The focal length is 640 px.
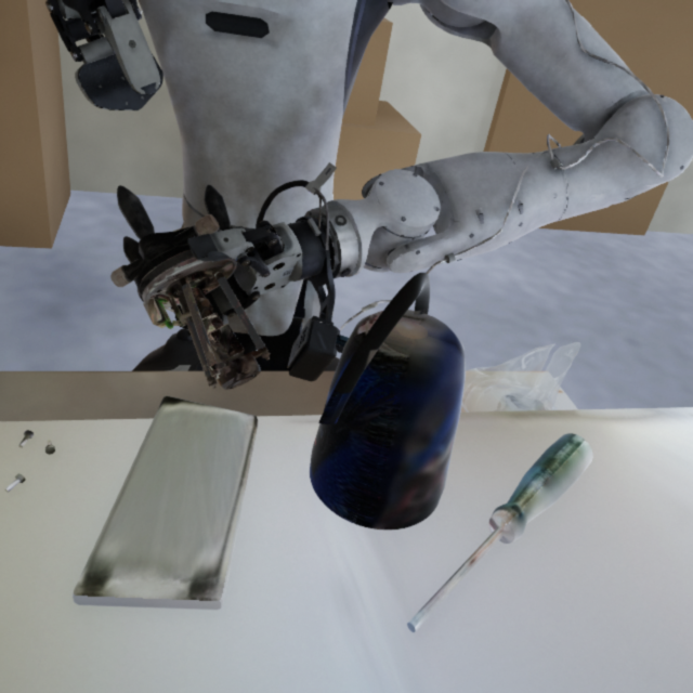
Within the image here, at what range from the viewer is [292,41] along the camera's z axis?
0.695 metres

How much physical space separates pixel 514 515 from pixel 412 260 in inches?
13.09

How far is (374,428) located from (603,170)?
19.19 inches

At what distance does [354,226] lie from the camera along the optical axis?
63.8 centimetres

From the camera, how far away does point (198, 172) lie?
2.812ft

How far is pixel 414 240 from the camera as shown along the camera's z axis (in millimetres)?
669

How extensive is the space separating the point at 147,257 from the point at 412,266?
0.281 metres

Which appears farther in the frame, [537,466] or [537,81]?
[537,81]

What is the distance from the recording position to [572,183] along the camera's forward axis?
27.63 inches

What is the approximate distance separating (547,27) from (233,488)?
60.8cm

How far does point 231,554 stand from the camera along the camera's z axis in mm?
376

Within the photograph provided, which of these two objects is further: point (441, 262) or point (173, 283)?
point (441, 262)

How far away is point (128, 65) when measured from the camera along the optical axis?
1.389 feet

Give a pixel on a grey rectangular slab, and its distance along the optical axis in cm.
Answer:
(157, 550), 36.7 cm

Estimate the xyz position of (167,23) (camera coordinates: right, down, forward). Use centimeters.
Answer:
(-19.7, -35.6, 70.1)

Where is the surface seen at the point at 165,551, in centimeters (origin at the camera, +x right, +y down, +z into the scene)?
(-10.5, 11.9, 36.8)

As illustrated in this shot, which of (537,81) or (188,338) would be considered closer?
(537,81)

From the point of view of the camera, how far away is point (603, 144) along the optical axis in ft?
2.322

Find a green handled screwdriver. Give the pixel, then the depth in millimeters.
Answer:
[539,494], 438 millimeters

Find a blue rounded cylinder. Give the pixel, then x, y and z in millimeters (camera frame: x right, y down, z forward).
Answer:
[354,473], at (5, 80, 402)
